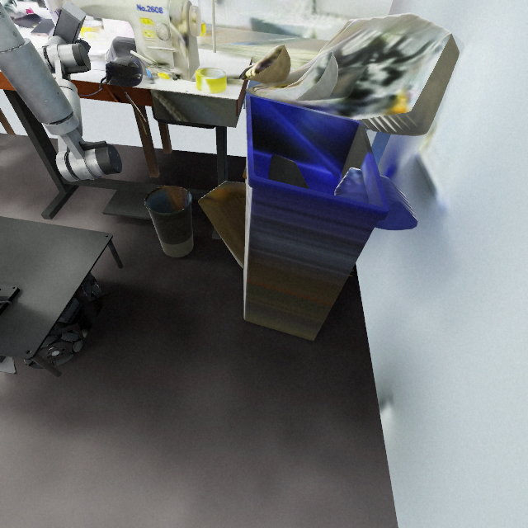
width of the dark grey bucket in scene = 0.18 m
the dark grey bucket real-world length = 0.35 m
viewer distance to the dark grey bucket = 1.43 m
